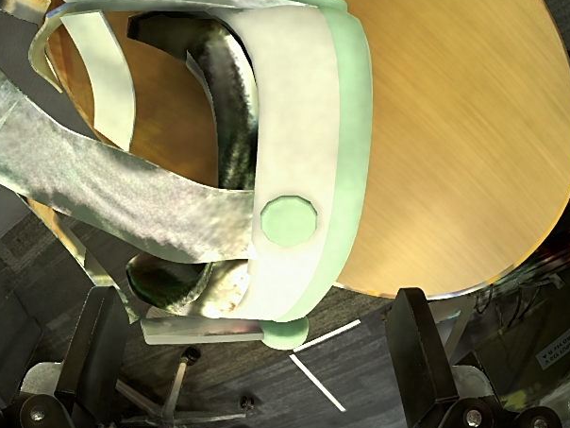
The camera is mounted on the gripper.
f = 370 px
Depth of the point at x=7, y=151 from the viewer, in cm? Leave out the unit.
12

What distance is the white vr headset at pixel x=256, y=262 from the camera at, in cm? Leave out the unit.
18

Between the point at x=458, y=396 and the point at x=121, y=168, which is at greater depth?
point at x=121, y=168

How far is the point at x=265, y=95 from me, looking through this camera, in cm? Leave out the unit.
14

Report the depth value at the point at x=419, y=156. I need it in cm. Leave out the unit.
25

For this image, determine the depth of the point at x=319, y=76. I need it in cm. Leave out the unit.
14

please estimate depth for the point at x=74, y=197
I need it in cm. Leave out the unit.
14

